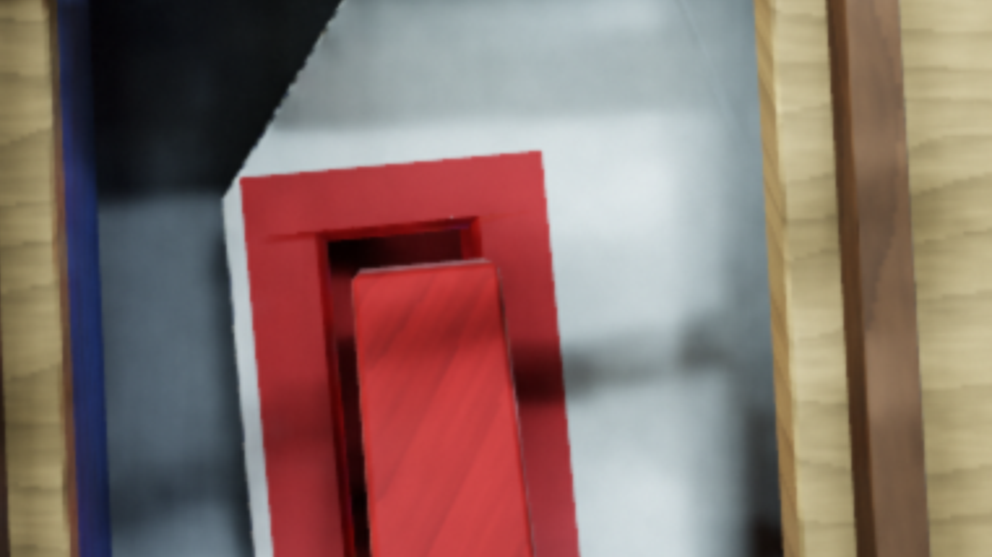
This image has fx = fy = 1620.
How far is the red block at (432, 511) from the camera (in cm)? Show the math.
Actual span ≈ 1.4 cm
Edge pixels: (369, 517), (528, 504)
Span in pixels = √((528 − 369)² + (517 − 504)²) = 160 px
Depth = focal length × actual span / span in pixels = 1620 × 1.4 / 160 = 14.2 cm
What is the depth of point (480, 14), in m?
0.171
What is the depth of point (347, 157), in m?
0.170
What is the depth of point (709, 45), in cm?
17.3
